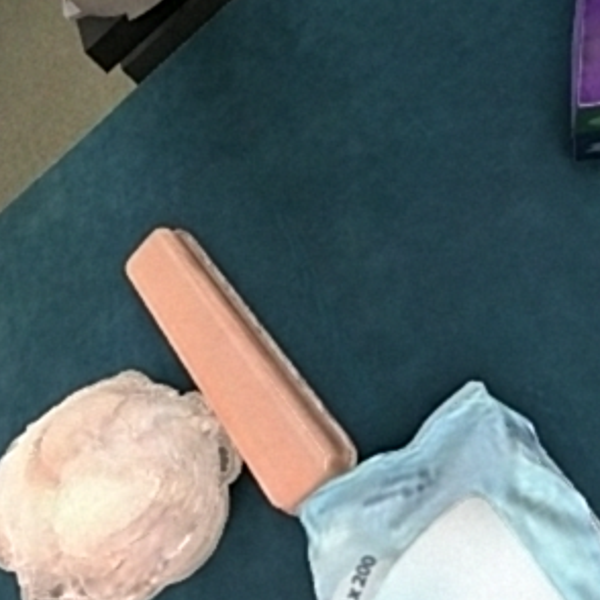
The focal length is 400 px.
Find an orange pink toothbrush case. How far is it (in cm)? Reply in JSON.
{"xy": [176, 296], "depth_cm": 24.2}
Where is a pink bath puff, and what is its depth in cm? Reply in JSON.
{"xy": [78, 519], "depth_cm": 16.9}
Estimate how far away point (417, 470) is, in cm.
16.7
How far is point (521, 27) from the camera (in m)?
0.209
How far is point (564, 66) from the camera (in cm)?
19.7
